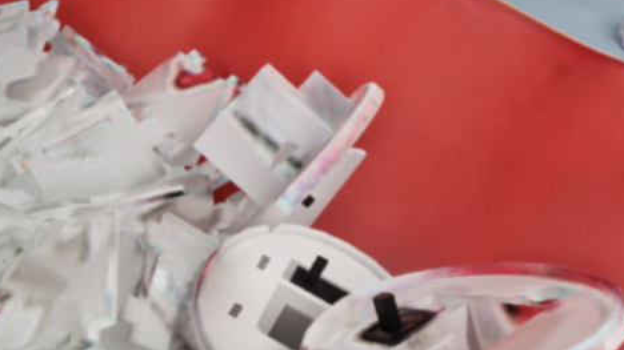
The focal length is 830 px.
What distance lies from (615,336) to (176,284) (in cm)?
5.2

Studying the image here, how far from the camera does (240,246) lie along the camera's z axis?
4.38 inches

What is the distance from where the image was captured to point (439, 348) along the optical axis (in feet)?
0.299

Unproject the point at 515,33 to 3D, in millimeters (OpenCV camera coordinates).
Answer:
(32, -22, 131)

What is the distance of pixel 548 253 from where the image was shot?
10.0cm

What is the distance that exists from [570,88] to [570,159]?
1.9cm

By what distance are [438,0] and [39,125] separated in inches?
2.73

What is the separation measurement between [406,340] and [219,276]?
2.8 centimetres

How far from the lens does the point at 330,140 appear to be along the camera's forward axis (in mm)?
114

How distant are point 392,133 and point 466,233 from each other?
26 mm

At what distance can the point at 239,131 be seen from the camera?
117 mm

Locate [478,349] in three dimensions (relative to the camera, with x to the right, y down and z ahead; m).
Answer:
(0.018, 0.019, 0.096)

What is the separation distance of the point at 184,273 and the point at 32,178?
4.6 cm

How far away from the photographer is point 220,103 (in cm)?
14.3

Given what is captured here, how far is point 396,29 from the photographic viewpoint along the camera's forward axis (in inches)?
5.57

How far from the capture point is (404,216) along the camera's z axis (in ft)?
0.429

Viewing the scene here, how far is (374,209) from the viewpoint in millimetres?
135

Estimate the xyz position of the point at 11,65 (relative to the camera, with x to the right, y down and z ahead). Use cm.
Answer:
(-5.4, -2.0, 14.4)
